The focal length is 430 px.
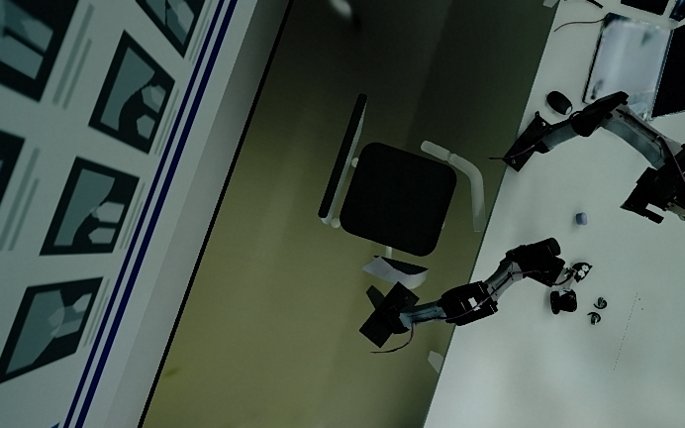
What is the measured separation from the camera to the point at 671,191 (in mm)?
1115

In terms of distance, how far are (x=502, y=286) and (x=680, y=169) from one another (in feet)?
1.629

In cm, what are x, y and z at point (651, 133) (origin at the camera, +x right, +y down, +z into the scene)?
(75.9, -19.6, 106.2)

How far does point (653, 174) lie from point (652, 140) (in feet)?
0.728

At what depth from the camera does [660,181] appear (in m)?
1.108

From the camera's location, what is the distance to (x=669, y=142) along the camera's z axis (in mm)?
1052

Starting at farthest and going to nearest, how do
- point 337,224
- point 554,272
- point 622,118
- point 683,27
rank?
point 337,224, point 683,27, point 554,272, point 622,118

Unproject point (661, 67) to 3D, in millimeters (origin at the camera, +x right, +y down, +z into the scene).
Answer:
(1164, -529, 1583)

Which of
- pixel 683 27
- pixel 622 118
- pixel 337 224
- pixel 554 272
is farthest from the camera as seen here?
pixel 337 224

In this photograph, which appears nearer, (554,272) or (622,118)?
(622,118)

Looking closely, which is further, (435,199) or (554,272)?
(435,199)

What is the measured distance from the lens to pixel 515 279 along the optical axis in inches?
48.91

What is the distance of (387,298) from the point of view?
60.33 inches

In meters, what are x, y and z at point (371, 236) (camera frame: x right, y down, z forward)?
(0.132, 0.097, 1.855)

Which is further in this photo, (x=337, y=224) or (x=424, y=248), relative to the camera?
(x=337, y=224)

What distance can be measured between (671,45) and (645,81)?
153 millimetres

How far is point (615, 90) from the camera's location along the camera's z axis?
157.9 cm

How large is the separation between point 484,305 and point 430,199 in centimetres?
75.5

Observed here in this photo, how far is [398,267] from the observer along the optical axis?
1.616 m

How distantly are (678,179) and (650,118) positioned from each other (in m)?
0.656

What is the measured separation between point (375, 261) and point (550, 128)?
0.737 m

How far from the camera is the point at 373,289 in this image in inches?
82.63

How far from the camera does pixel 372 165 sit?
187.5 centimetres
